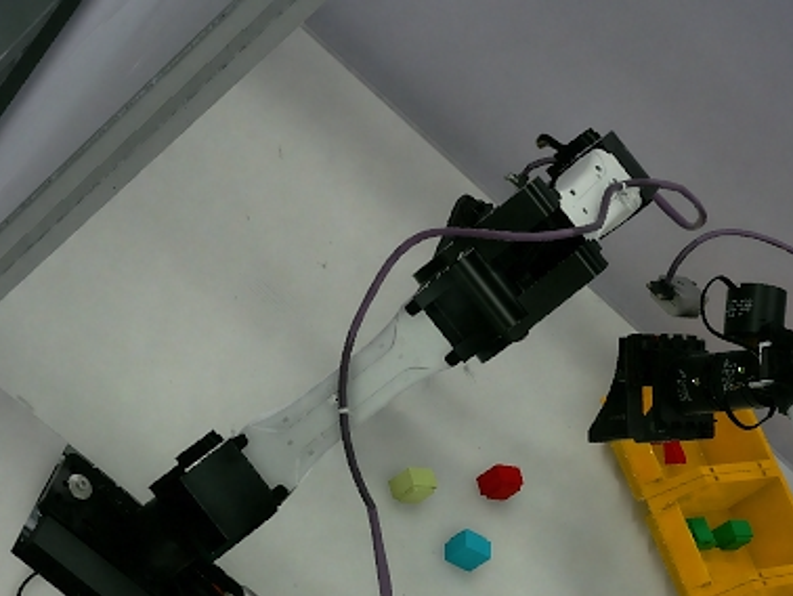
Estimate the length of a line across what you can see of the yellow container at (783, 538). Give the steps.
Real span ~ 12.3 cm
Edge pixels: (716, 474), (746, 583)
Apparent span = sqrt((746 - 716)**2 + (583 - 474)**2) = 113 px
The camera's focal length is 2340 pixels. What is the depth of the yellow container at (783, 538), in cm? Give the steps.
Depth = focal length * real span / apparent span = 2340 * 12.3 / 113 = 254.7 cm
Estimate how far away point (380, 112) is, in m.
2.548
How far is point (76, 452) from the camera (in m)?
2.014
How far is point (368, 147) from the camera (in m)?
2.501
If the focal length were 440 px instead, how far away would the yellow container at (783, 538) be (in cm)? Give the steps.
Depth = focal length * real span / apparent span = 440 * 12.3 / 113 = 47.9 cm
